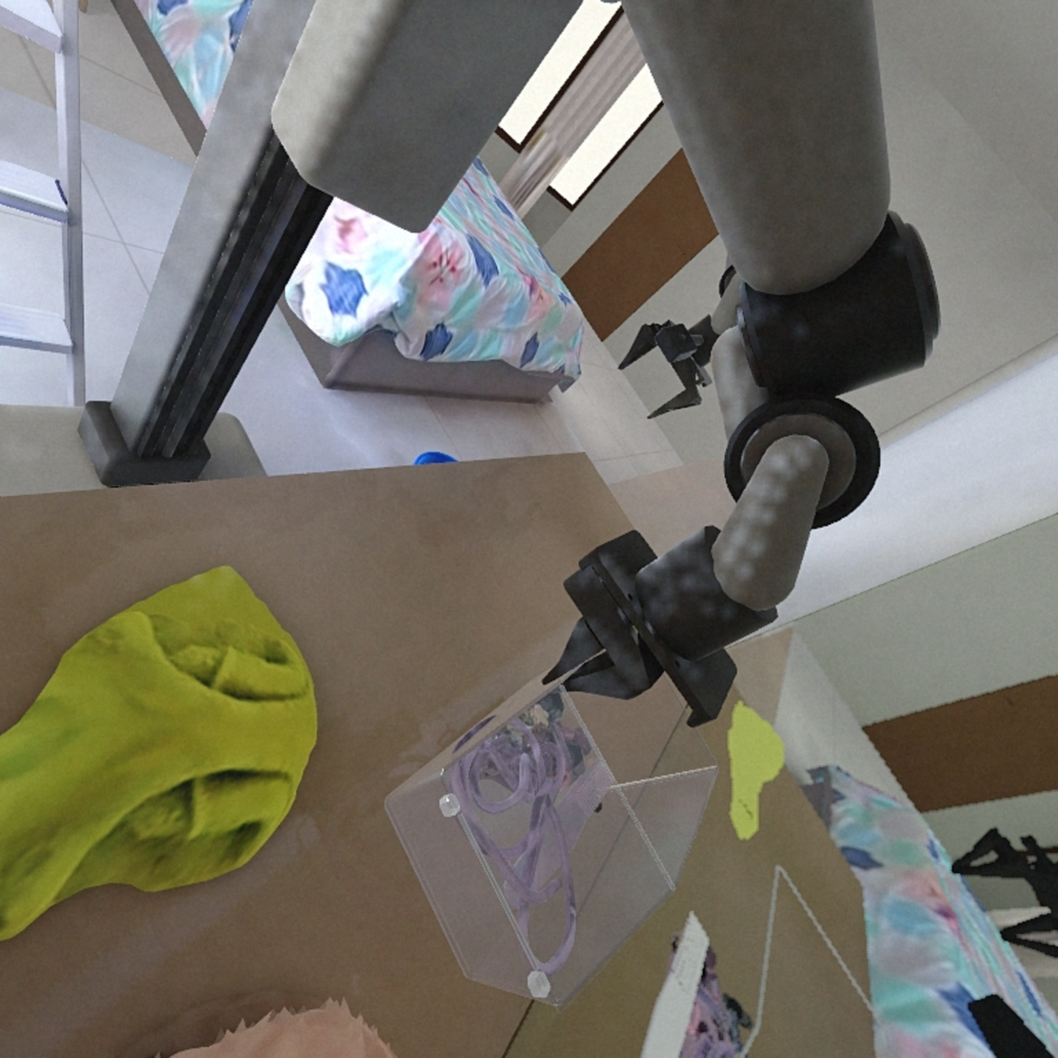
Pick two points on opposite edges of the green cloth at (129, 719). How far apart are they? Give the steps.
Physical size ≈ 12.8 cm
Opposite edges: (101, 624), (178, 886)
Apparent size = √((178 - 101)² + (886 - 624)²) = 273 px
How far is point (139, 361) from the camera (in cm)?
75.3
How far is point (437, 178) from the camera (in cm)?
52.2
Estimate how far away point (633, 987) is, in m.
0.274
